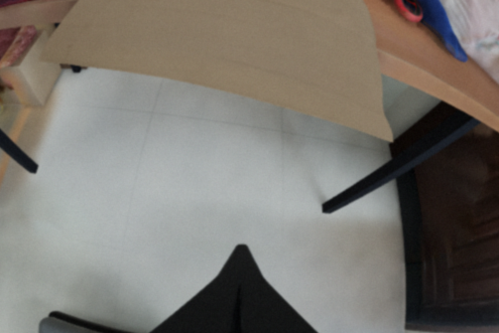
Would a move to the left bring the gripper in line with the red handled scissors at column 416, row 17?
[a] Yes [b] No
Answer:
[b]
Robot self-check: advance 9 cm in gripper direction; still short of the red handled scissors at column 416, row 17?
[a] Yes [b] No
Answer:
[a]
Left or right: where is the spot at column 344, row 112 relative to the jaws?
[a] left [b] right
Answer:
[b]
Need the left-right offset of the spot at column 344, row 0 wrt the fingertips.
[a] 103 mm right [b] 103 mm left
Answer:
[a]
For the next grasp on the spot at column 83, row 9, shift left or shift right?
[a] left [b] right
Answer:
[a]
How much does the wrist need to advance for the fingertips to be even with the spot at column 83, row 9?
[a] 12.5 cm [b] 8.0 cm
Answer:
[b]
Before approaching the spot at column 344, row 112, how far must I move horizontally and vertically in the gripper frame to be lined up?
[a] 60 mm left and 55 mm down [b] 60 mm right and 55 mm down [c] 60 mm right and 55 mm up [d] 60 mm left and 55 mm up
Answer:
[c]
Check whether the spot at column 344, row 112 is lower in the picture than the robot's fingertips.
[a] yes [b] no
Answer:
[b]
